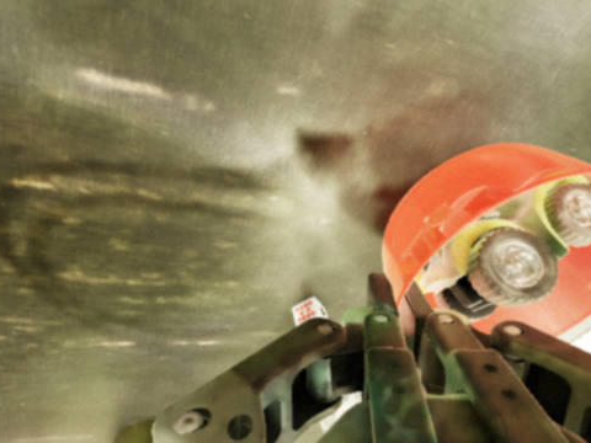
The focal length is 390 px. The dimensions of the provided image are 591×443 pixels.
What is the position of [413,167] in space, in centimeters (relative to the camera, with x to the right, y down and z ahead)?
(6.0, -2.7, 19.5)

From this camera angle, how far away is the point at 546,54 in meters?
0.17

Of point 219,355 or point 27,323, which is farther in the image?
point 219,355

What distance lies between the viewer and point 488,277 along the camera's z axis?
0.13m

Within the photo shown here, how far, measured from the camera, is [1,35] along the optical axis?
5.26 inches

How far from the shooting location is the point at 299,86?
0.525 ft

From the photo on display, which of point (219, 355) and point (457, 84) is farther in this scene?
point (219, 355)

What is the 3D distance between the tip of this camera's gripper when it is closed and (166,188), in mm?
108

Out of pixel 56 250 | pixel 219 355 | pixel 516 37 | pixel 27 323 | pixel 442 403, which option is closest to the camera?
pixel 442 403

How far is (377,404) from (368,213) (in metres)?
0.14

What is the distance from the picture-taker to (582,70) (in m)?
0.18

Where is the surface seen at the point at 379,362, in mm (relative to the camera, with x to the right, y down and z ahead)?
(21, 34, 95)

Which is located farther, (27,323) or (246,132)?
(27,323)

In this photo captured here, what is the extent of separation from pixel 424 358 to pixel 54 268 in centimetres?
17.0

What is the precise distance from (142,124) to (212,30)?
0.151ft

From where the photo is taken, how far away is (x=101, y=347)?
0.23 m

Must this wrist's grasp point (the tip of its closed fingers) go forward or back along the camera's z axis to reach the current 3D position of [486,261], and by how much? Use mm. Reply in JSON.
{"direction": "back", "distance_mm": 34}

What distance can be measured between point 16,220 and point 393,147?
16.8 cm

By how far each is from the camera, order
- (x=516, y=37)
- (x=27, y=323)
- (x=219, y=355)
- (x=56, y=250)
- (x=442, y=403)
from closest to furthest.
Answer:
(x=442, y=403), (x=516, y=37), (x=56, y=250), (x=27, y=323), (x=219, y=355)

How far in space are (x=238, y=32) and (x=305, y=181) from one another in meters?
0.07

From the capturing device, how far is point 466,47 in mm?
162

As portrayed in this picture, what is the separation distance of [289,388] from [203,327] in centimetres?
14.5

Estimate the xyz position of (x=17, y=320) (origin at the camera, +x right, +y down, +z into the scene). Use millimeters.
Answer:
(-139, 50, 208)

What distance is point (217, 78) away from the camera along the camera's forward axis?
0.501 feet

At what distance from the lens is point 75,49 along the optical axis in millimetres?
139

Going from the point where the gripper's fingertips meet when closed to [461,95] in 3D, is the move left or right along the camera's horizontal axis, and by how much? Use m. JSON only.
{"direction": "right", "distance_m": 0.035}

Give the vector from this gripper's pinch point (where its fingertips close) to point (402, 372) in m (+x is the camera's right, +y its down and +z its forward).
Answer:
(-0.016, 0.004, -0.077)
